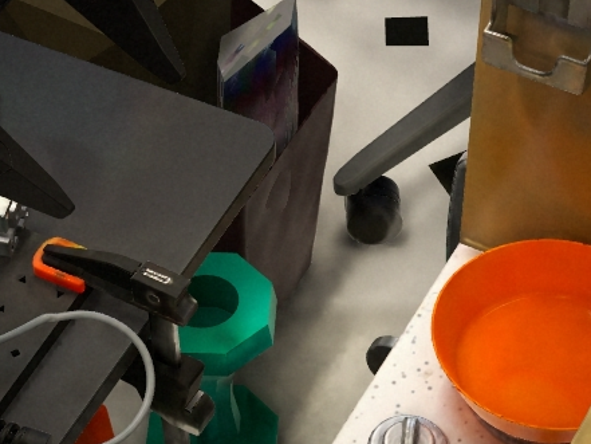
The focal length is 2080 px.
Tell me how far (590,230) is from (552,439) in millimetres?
164

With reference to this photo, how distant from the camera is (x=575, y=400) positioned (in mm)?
1360

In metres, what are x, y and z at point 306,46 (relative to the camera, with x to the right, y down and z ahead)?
(0.011, -0.174, 2.072)

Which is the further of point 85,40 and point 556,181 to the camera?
point 85,40

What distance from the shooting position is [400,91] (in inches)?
94.01

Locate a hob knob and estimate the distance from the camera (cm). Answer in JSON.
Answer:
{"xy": [402, 435], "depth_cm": 134.8}

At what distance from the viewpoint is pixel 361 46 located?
2.44 meters

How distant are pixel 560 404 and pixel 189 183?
11.06 inches

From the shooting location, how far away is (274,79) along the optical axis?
1933mm

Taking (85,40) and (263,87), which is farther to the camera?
(263,87)

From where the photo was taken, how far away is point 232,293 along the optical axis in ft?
6.32

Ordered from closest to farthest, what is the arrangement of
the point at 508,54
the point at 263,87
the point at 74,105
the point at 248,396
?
the point at 508,54
the point at 74,105
the point at 263,87
the point at 248,396

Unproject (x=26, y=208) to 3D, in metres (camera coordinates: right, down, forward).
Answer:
(-0.166, -0.008, 1.282)

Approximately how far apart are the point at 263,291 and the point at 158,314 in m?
0.69

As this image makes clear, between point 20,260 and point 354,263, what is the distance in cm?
97.6

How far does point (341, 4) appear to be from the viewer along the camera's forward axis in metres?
2.49

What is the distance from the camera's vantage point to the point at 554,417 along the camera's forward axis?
4.430 ft

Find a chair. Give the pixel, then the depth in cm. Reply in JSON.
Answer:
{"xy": [374, 192], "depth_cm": 220.1}

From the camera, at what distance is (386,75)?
2.41 m
